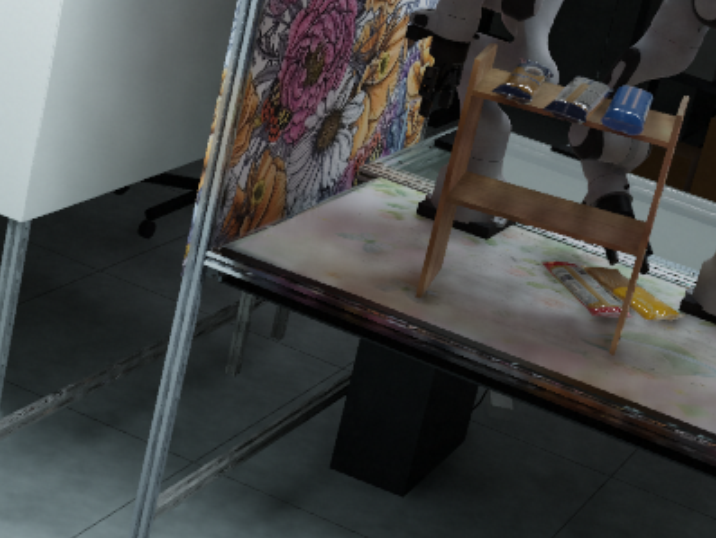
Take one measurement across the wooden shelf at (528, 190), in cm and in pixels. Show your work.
True size ≈ 39.8 cm
Endpoints: (447, 167), (652, 226)
Size in the image = sqrt((652 - 447)^2 + (226 - 167)^2) = 213 px
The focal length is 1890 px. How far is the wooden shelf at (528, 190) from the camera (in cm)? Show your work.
Depth = focal length * true size / size in the image = 1890 * 39.8 / 213 = 353.2 cm
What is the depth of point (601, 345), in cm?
359.9
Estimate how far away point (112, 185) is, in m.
4.069
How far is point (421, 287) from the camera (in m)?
3.605
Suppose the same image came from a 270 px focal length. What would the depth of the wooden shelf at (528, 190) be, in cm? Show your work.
Depth = focal length * true size / size in the image = 270 * 39.8 / 213 = 50.5 cm
